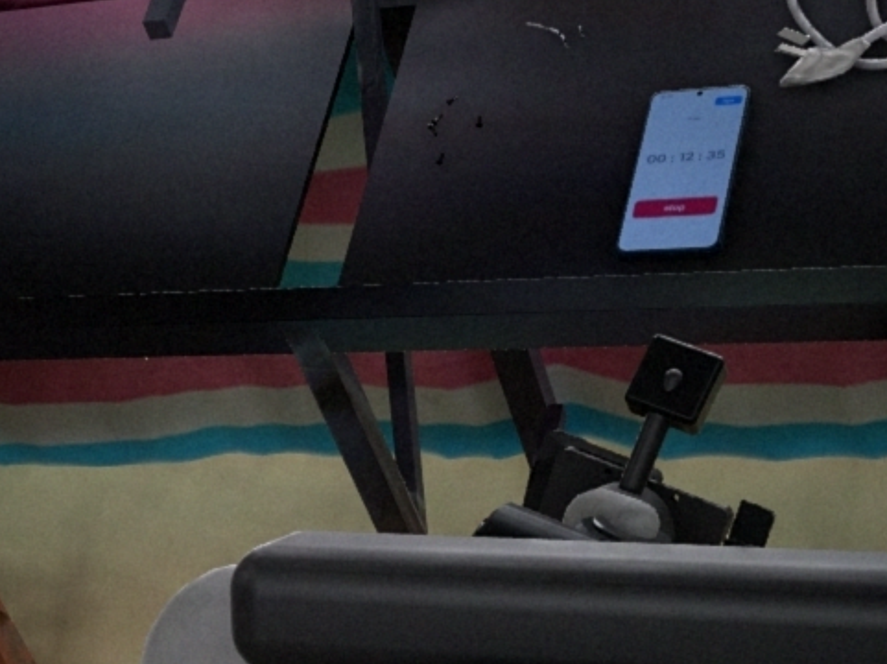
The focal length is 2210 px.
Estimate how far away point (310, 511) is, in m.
2.51
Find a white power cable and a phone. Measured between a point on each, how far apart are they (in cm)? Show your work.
White power cable: pixel (812, 59), depth ≈ 160.0 cm
Phone: pixel (681, 122), depth ≈ 163.3 cm
Difference across the image ≈ 9.5 cm
Depth difference = 163.3 - 160.0 = 3.3 cm
Total distance = √(difference across the image² + depth difference²) = √(9.5² + 3.3²) = 10.1 cm
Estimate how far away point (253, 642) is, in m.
0.55
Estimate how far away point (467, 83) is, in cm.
175.4
